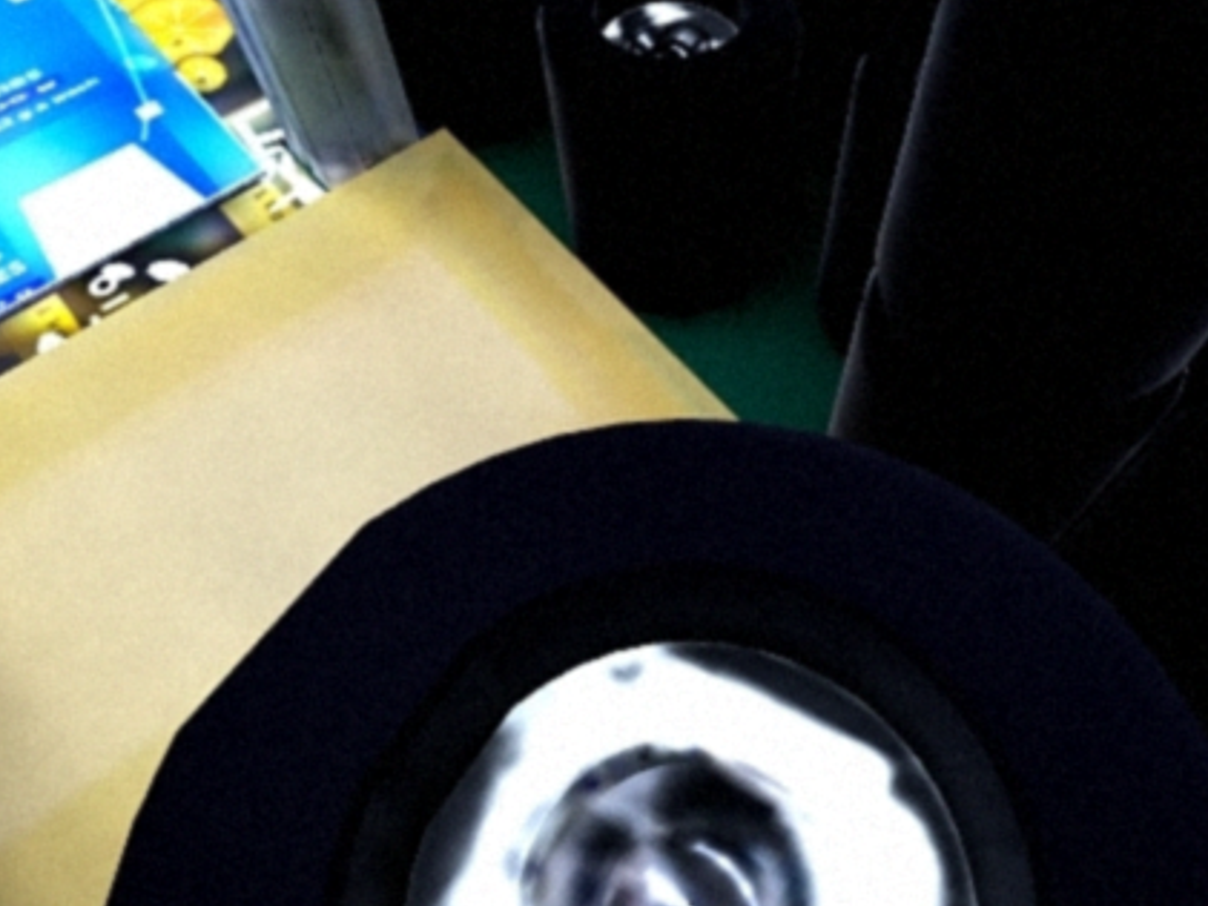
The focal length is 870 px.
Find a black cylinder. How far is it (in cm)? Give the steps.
Pixel: (672, 173)
Edges: (556, 141), (794, 102)
Size in pixels = √((794 − 556)² + (141 − 102)²) = 241 px
Real size ≈ 8.5 cm
Distance from the camera = focal length × real size ÷ size in pixels = 870 × 8.5 ÷ 241 = 30.7 cm
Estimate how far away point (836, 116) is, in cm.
41.6
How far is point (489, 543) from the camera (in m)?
0.08
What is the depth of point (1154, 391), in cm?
22.4
